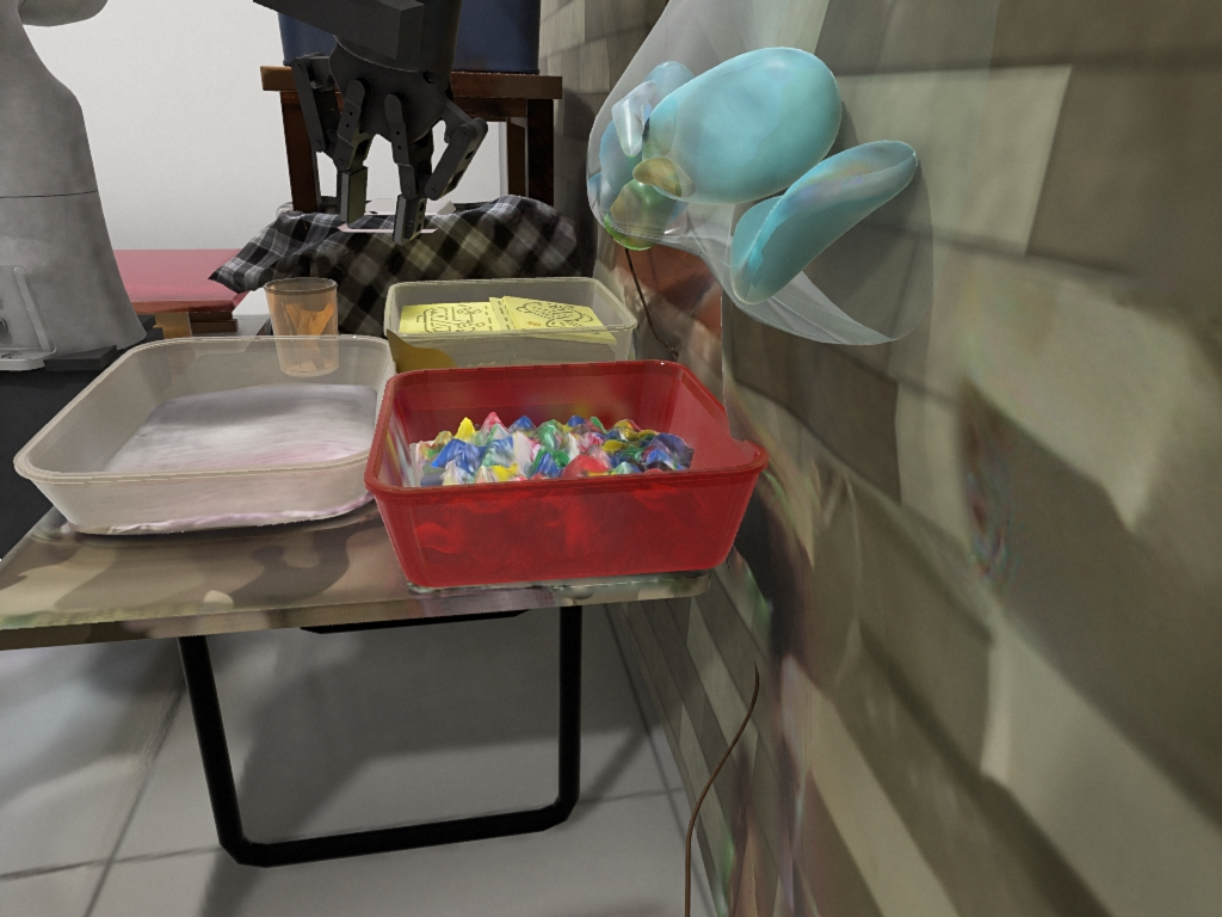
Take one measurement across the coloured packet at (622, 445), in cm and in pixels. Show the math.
True size ~ 5.8 cm
Opposite edges: (577, 444), (670, 448)
Size in the image = sqrt((670 - 577)**2 + (448 - 444)**2) = 93 px
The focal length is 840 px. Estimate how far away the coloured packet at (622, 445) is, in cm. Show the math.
Depth = focal length * true size / size in the image = 840 * 5.8 / 93 = 52.4 cm
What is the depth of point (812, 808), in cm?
38.8
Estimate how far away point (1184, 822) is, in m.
0.193
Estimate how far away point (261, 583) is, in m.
0.426
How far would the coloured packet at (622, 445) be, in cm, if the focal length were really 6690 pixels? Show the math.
Depth = focal length * true size / size in the image = 6690 * 5.8 / 93 = 417.2 cm
